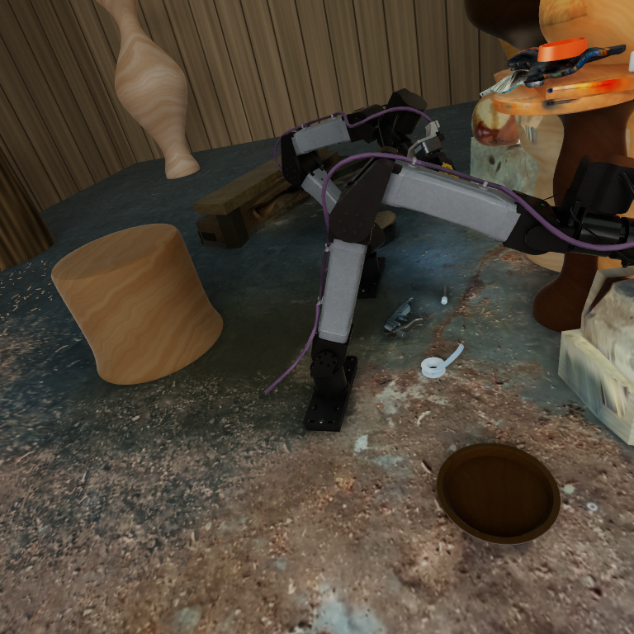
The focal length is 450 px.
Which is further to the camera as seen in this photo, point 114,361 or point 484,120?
point 484,120

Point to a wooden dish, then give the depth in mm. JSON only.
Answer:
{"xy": [513, 493], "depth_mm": 638}

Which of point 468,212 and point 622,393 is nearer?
point 468,212

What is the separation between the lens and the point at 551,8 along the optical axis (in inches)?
28.56

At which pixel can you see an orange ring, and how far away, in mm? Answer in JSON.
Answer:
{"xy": [571, 46], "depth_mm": 654}

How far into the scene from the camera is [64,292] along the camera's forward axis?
1.00m

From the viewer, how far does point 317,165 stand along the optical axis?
3.891ft

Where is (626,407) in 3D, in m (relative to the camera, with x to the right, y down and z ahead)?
(0.448, 0.131, 0.651)

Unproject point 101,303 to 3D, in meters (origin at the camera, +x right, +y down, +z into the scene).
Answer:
(-0.472, -0.030, 0.988)

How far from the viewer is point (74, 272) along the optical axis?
0.99 metres

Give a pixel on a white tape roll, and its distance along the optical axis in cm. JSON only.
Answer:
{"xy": [426, 363], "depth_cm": 90.0}

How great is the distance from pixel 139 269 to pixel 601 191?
856mm

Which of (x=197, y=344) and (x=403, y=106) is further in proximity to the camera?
(x=197, y=344)

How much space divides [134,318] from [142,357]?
10.3 centimetres

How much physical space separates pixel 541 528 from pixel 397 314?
57.1 cm

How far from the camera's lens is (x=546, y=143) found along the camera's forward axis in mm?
918

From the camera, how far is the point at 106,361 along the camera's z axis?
42.98 inches

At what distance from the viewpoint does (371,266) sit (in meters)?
1.21

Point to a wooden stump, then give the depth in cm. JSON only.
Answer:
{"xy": [147, 307], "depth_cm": 102.0}

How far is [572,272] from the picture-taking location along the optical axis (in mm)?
887

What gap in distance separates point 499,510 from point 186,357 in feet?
2.52
